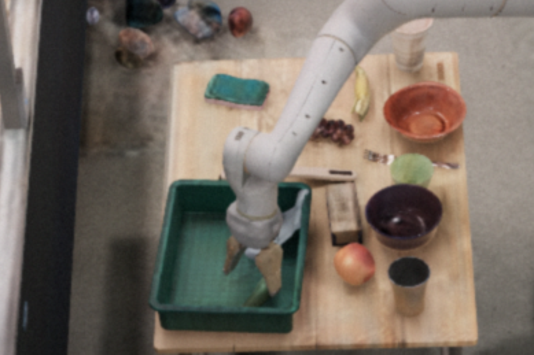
From the lens, the dish brush @ x=317, y=173 is about 4.25 m away.
For the dark purple bowl @ x=409, y=213, the width is 0.14 m.
The distance between the lens and the eraser is 4.18 m.
